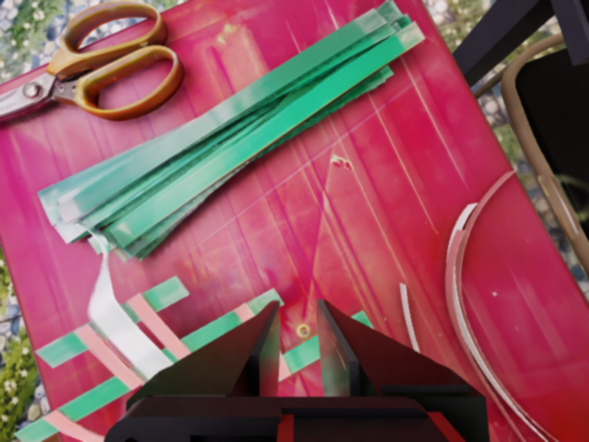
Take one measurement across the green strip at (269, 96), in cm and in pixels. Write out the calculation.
True size ≈ 18.6 cm
Endpoints: (195, 141), (390, 24)
Size in the image = √((390 - 195)² + (141 - 24)²) = 227 px
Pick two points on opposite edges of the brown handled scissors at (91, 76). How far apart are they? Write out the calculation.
True size ≈ 10.0 cm
Endpoints: (91, 6), (92, 115)
Size in the image = √((92 - 91)² + (115 - 6)²) = 109 px
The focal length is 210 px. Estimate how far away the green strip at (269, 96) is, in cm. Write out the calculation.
Distance = focal length × true size / size in the image = 210 × 18.6 / 227 = 17.2 cm
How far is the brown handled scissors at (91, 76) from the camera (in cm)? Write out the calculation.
Distance = focal length × true size / size in the image = 210 × 10.0 / 109 = 19.3 cm
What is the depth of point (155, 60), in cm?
18.8
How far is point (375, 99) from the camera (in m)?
0.185
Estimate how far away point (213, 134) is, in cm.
17.7
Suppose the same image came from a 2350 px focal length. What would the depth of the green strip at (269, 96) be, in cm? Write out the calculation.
Distance = focal length × true size / size in the image = 2350 × 18.6 / 227 = 192.6 cm
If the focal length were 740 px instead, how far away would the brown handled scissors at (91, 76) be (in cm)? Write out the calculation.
Distance = focal length × true size / size in the image = 740 × 10.0 / 109 = 67.9 cm
